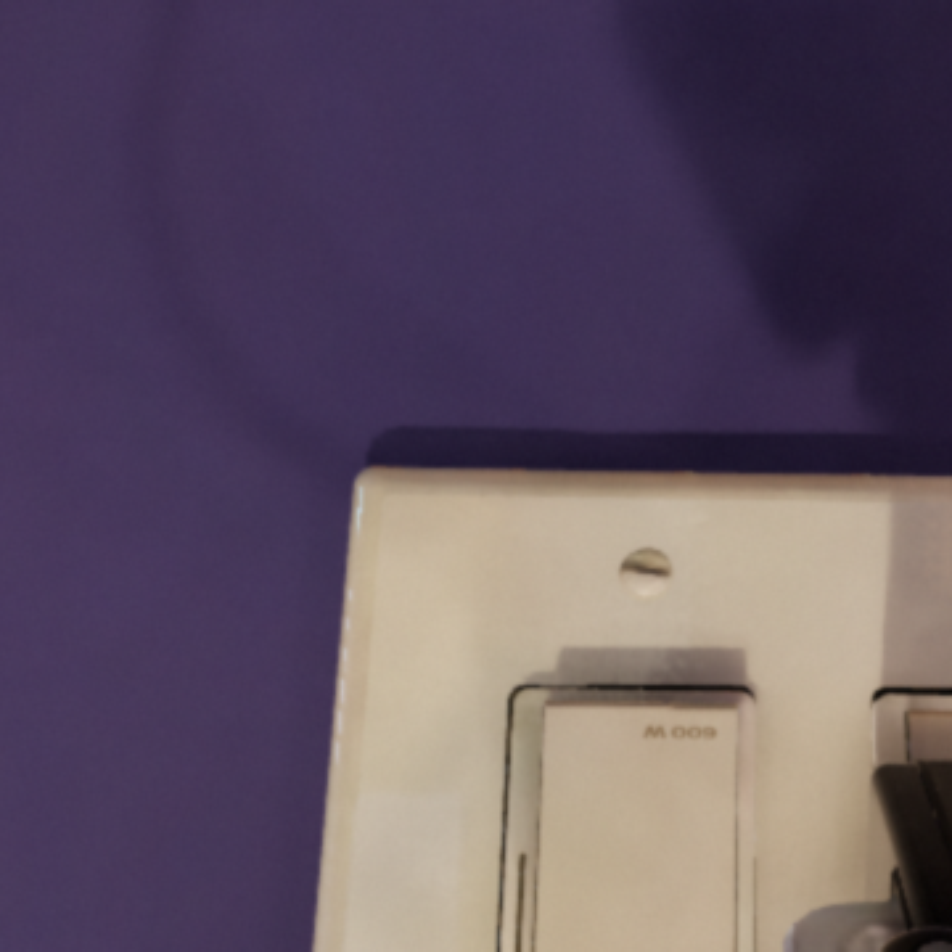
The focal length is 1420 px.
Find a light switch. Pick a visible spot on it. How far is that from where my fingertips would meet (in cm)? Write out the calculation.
Where the fingertips would meet: at (917, 842), depth ~ 16.2 cm
Light switch: at (596, 863), depth ~ 17.3 cm
Forward = object depth - fingertip depth = 17.3 - 16.2 = 1.1 cm
Right of the fingertips ~ -3.7 cm
Down from the fingertips ~ 0.5 cm
Total distance = sqrt(forward**2 + right**2 + down**2) = sqrt(1.1**2 + (-3.7)**2 + 0.5**2) = 3.9 cm
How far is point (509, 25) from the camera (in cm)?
21.6
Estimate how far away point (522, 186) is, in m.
0.21
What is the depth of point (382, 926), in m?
0.17
